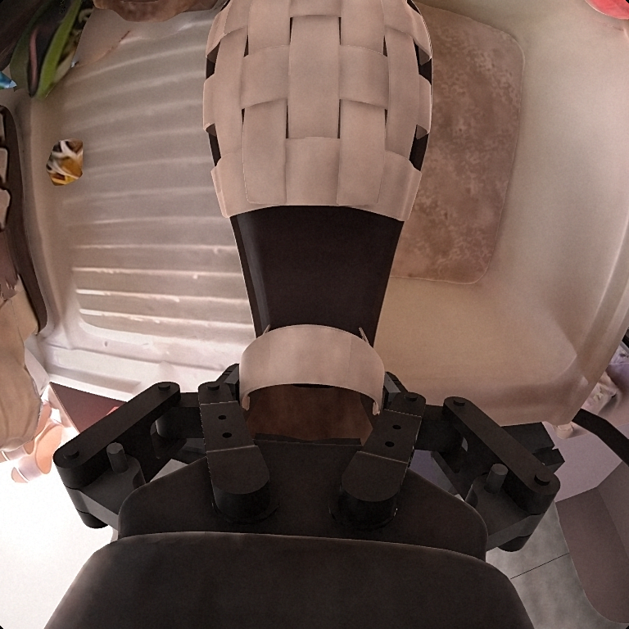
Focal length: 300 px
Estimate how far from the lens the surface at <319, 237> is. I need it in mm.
134 mm.
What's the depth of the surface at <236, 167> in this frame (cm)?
8.3 cm.
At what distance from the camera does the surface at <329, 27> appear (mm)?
63 mm.
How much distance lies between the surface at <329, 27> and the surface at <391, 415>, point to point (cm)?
12.0 cm.
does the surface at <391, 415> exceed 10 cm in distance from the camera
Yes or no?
No.
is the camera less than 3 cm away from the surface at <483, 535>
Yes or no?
No.
